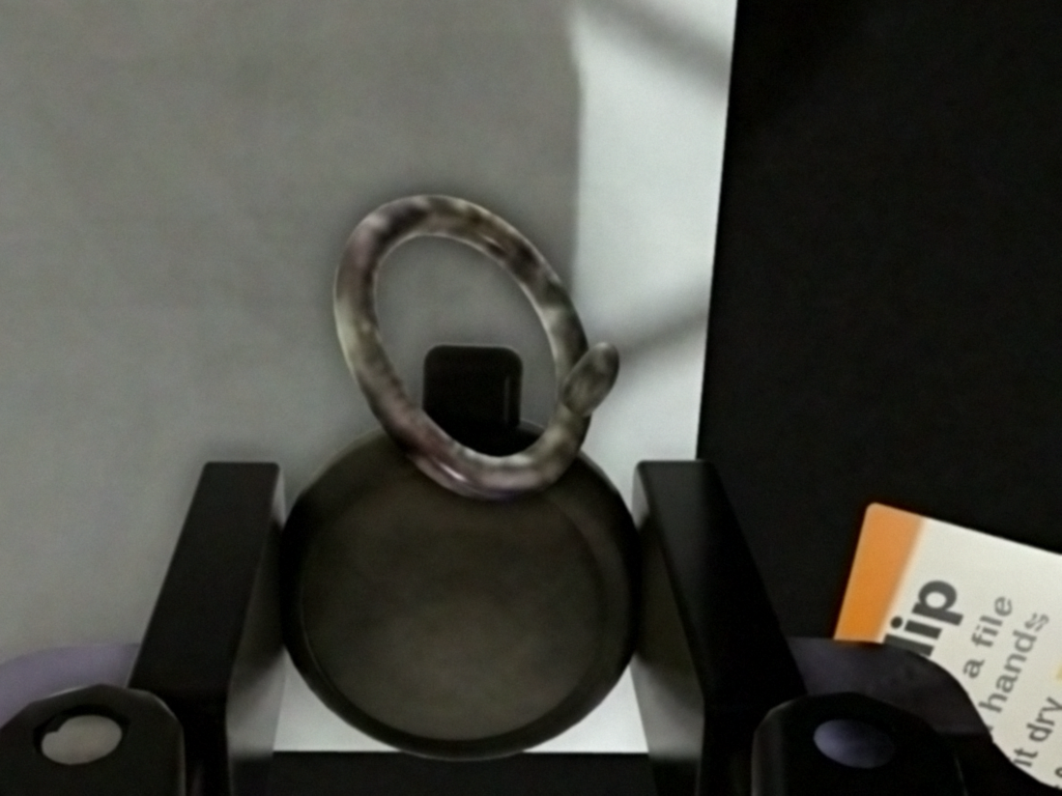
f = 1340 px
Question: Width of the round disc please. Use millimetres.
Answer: Somewhere near 26 mm.

